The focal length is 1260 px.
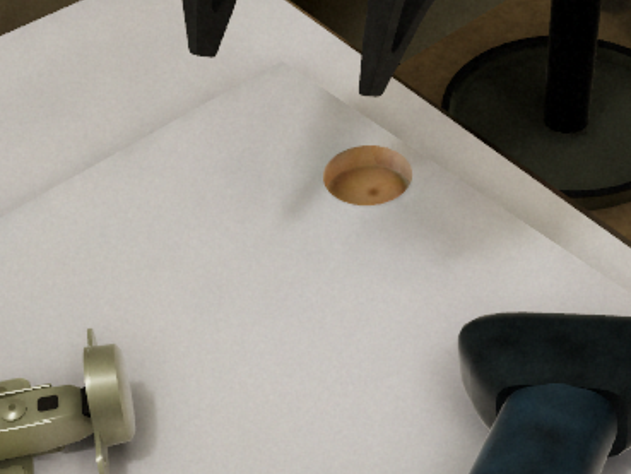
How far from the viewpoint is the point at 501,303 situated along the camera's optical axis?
1.464 ft

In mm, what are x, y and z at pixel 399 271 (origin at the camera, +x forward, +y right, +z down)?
(461, 31, 13)

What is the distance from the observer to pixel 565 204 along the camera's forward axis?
0.501 meters

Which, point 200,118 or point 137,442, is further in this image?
point 200,118

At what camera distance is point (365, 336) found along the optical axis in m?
0.440

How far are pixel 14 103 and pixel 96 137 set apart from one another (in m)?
0.048

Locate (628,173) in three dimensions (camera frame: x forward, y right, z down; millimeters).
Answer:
(1523, 384, -78)

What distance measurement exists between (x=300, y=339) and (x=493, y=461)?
0.108 meters

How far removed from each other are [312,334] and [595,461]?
120 mm

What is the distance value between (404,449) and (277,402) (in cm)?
4.6

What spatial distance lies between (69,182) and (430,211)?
0.474 feet

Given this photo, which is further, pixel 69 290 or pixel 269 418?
pixel 69 290

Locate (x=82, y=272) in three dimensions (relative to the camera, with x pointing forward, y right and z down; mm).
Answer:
(472, -86, 13)

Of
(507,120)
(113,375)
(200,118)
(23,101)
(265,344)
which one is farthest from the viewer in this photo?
(507,120)

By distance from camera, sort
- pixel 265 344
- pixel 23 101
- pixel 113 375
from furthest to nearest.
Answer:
1. pixel 23 101
2. pixel 265 344
3. pixel 113 375

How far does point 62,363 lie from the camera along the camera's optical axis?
0.442 metres

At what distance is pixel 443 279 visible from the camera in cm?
45.7

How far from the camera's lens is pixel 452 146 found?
1.742 feet

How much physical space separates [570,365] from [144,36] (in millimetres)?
304

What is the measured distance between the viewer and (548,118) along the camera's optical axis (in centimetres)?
157.3

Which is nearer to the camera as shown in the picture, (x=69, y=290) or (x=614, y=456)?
(x=614, y=456)

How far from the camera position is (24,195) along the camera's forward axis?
0.527 meters

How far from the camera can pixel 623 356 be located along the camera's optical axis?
14.87 inches
